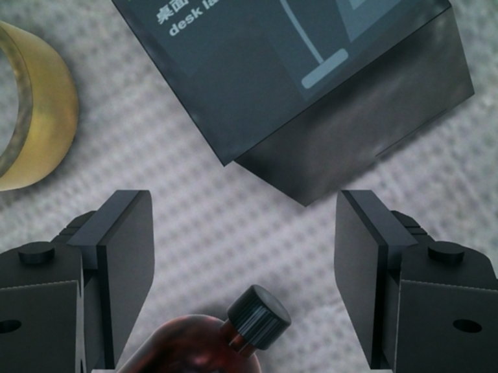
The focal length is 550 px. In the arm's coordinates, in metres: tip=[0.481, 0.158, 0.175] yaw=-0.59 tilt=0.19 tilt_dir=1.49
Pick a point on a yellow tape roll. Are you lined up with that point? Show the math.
Yellow tape roll: at (47, 80)
Where the gripper would land: (274, 186)
Gap right in the image ≈ -0.110 m
Gap up in the image ≈ 0.050 m
Image right, in the arm's axes = (cos(yaw), sin(yaw)) = (cos(-0.59), sin(-0.59)) = (0.831, -0.556)
Image up, in the arm's axes = (-sin(yaw), cos(yaw)) = (0.556, 0.831)
Move = gap right * image right + gap up * image up = -0.110 * (0.831, -0.556) + 0.050 * (0.556, 0.831) = (-0.064, 0.103) m
New position = tip + move = (0.481, 0.158) + (-0.064, 0.103) = (0.417, 0.261) m
Length of the move = sqrt((-0.064)^2 + 0.103^2) = 0.121 m
Lined up (within 0.02 m)? 0.121 >= 0.02, so no
